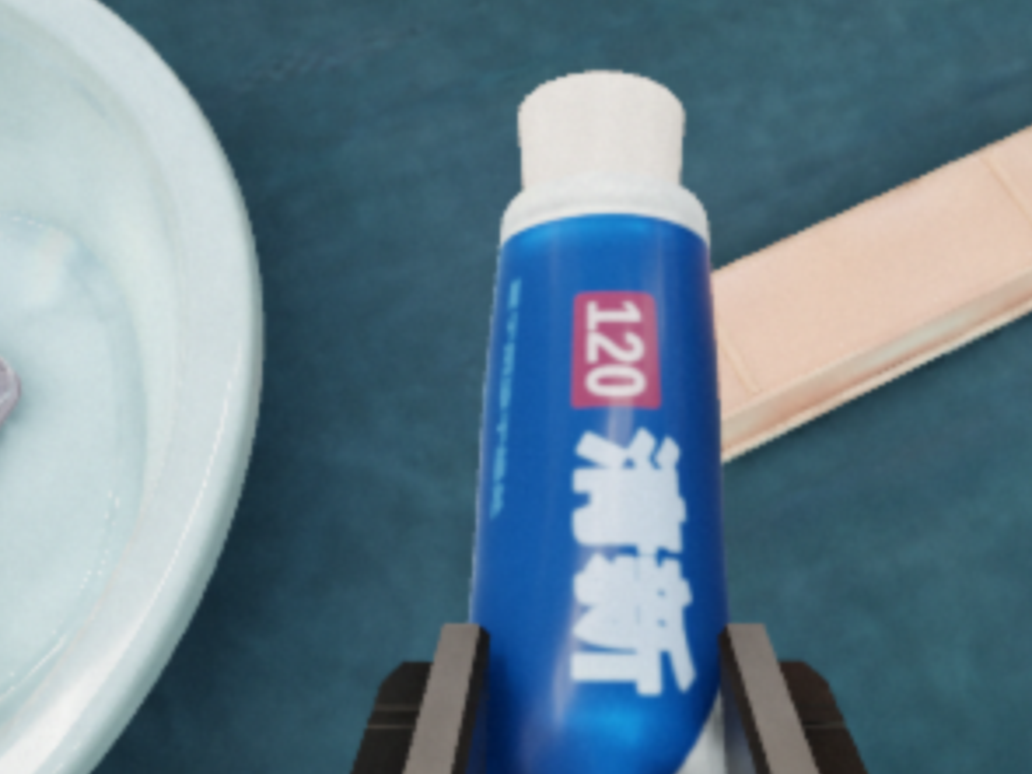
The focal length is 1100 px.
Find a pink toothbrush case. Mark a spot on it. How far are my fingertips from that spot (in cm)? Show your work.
Where the fingertips would meet: pixel (603, 711), depth ≈ 14.7 cm
Pink toothbrush case: pixel (883, 313), depth ≈ 30.2 cm
Ahead = object depth - fingertip depth = 30.2 - 14.7 = 15.5 cm
Right of the fingertips ≈ 8.1 cm
Down from the fingertips ≈ -5.2 cm
Total distance = √(ahead² + right² + down²) = √(15.5² + 8.1² + (-5.2)²) = 18.2 cm
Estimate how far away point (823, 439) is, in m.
0.31
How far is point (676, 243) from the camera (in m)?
0.16
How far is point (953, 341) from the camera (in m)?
0.32
